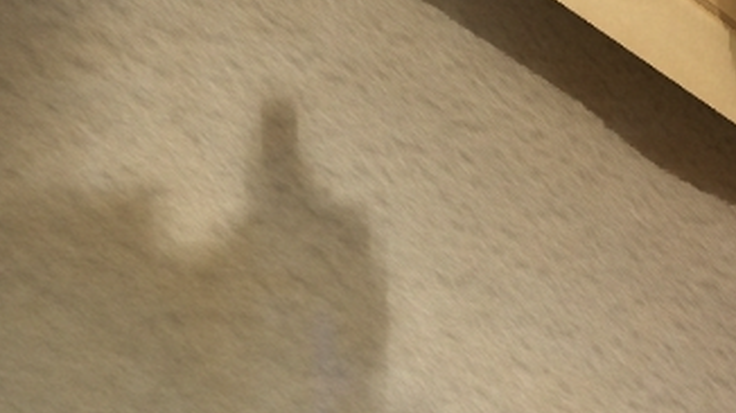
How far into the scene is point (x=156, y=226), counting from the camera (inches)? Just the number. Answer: 16.3
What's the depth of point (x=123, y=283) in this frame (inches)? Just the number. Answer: 15.7
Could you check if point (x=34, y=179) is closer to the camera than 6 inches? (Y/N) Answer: N
